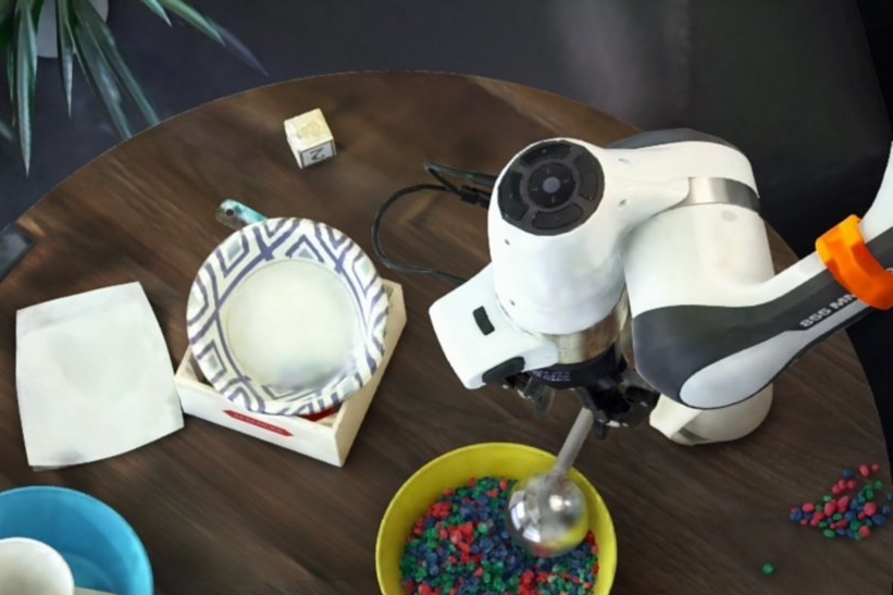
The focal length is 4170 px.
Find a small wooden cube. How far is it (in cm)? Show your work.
Pixel: (312, 139)
Edge pixels: (300, 114), (319, 161)
Size in the image = √((319 - 300)² + (161 - 114)²) = 51 px
Actual size ≈ 4.1 cm
Depth = focal length · actual size / size in the image = 4170 · 4.1 / 51 = 335.2 cm
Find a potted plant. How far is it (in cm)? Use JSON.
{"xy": [81, 32], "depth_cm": 388.9}
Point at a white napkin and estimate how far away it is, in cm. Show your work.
Pixel: (113, 346)
Edge pixels: (17, 393), (169, 357)
Size in the image = √((169 - 17)² + (393 - 357)²) = 156 px
Actual size ≈ 12.0 cm
Depth = focal length · actual size / size in the image = 4170 · 12.0 / 156 = 320.8 cm
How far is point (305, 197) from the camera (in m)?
3.256
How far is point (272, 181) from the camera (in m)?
3.264
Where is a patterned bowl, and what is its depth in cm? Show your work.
Pixel: (309, 319)
Edge pixels: (187, 317), (388, 317)
Size in the image = 388 - 187 = 201 px
Actual size ≈ 15.1 cm
Depth = focal length · actual size / size in the image = 4170 · 15.1 / 201 = 313.3 cm
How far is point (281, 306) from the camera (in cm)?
315.7
